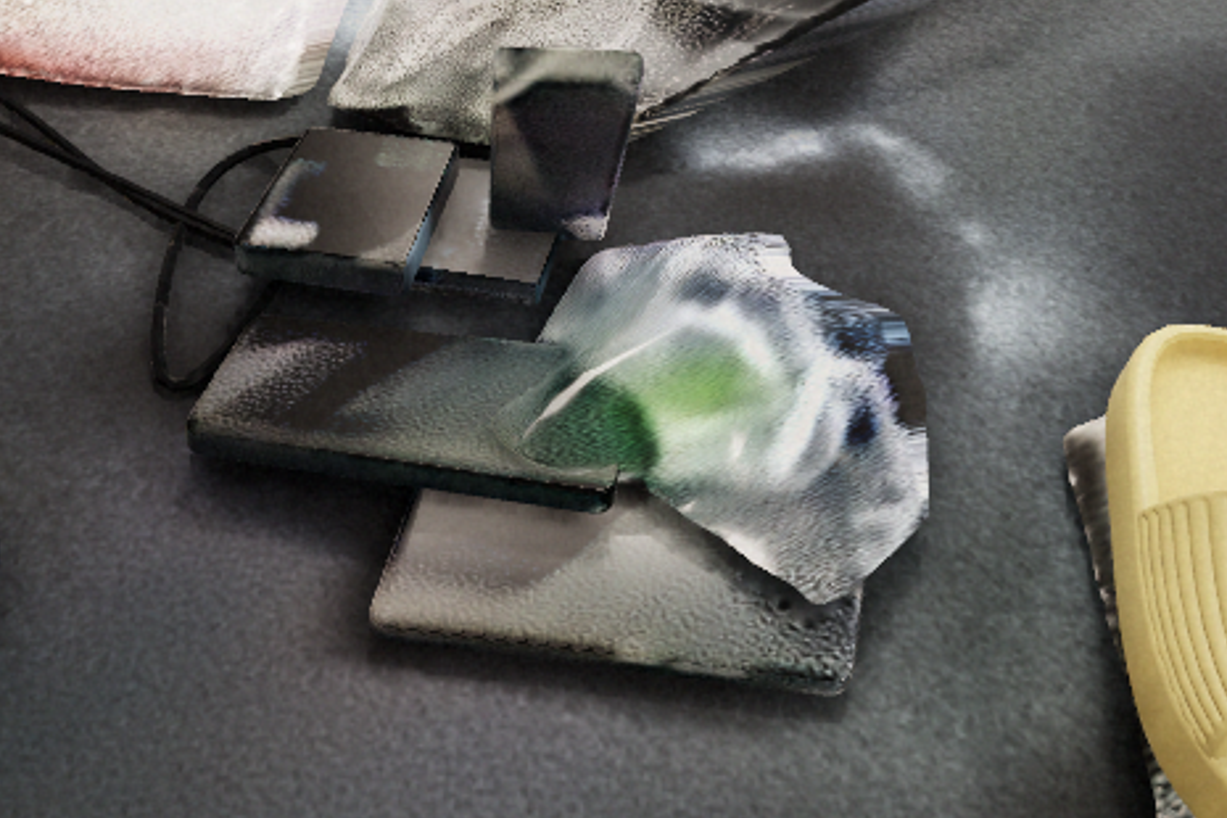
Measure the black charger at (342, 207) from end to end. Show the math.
Real size ≈ 7.7 cm
Endpoints: (261, 196), (437, 221)
Apparent size = √((437 - 261)² + (221 - 196)²) = 178 px
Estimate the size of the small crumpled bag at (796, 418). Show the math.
Real size ≈ 16.5 cm
Endpoints: (559, 301), (928, 484)
Apparent size = √((928 - 559)² + (484 - 301)²) = 412 px
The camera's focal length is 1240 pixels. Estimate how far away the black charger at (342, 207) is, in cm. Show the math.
Distance = focal length × real size / apparent size = 1240 × 7.7 / 178 = 53.6 cm
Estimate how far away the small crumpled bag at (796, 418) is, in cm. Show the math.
Distance = focal length × real size / apparent size = 1240 × 16.5 / 412 = 49.7 cm
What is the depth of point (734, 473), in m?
0.46
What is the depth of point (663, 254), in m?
0.55
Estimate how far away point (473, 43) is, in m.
0.59
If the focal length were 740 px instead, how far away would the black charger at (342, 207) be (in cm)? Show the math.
Distance = focal length × real size / apparent size = 740 × 7.7 / 178 = 32.0 cm
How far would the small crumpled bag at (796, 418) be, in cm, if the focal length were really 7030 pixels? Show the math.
Distance = focal length × real size / apparent size = 7030 × 16.5 / 412 = 281.5 cm
